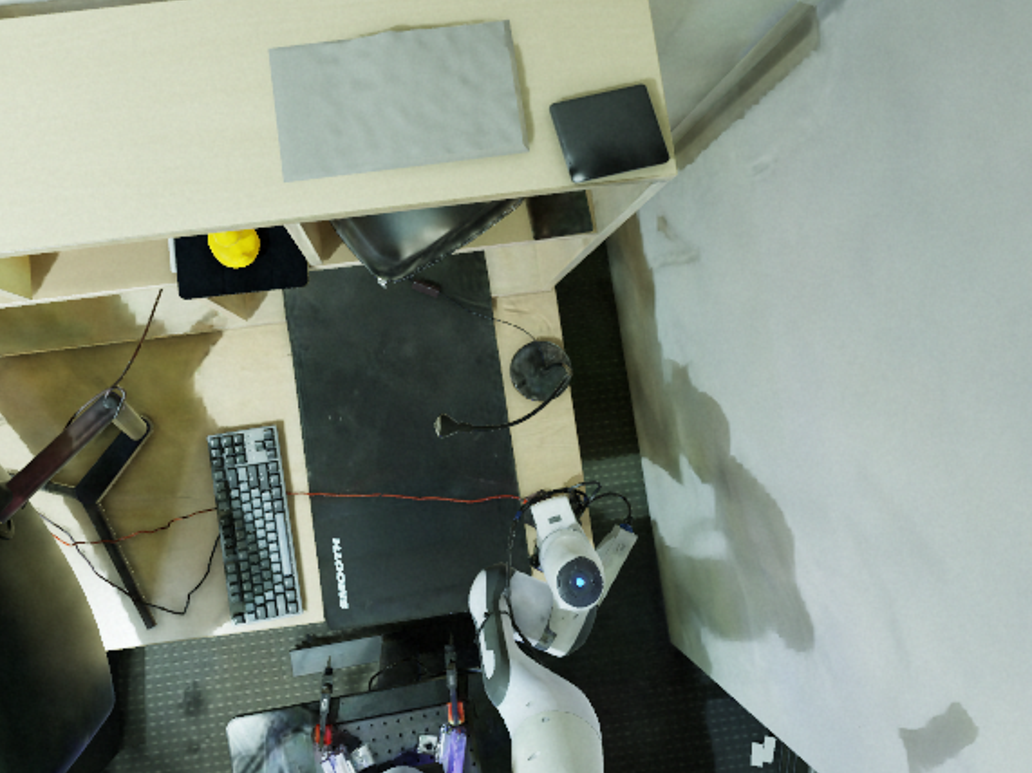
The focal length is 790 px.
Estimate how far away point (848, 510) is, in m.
1.225
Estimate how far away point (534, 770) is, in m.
0.907
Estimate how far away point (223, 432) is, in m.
1.539
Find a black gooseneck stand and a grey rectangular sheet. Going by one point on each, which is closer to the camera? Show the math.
Black gooseneck stand: pixel (552, 385), depth: about 153.4 cm
Grey rectangular sheet: pixel (387, 89), depth: about 81.6 cm
Comparison: 81.6 < 153.4
Closer: grey rectangular sheet
